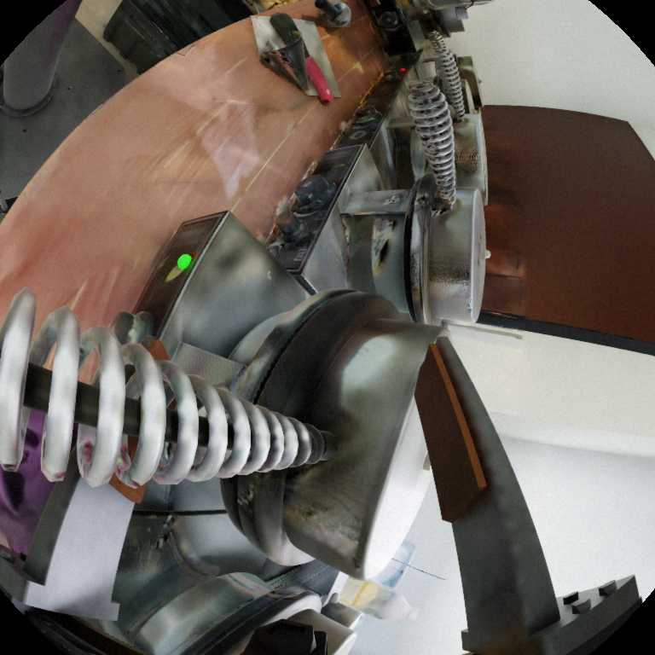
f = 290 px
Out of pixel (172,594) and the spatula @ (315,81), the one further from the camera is the spatula @ (315,81).
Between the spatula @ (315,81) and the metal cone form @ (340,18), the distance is 19.7 centimetres.
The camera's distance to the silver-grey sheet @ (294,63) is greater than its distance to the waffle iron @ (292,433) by 21.2 centimetres.
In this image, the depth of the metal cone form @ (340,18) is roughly 33.5 centimetres.
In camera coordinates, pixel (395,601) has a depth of 36.4 centimetres.
